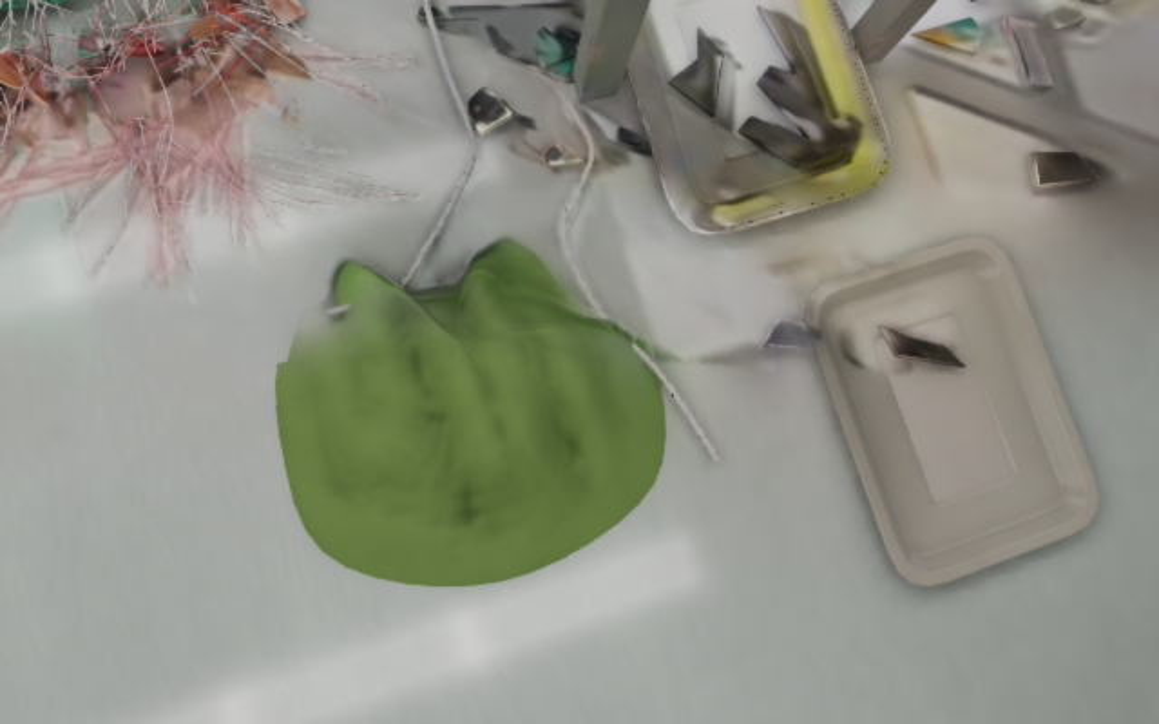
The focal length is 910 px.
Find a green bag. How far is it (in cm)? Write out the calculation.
Location: (415, 384)
Opposite edges: (280, 442), (659, 379)
Size in pixels = √((659 - 280)² + (442 - 379)²) = 384 px
Real size ≈ 28.7 cm
Distance from the camera = focal length × real size / size in pixels = 910 × 28.7 / 384 = 68.0 cm
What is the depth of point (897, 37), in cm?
72.4
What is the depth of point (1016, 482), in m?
0.725
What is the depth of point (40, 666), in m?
0.625
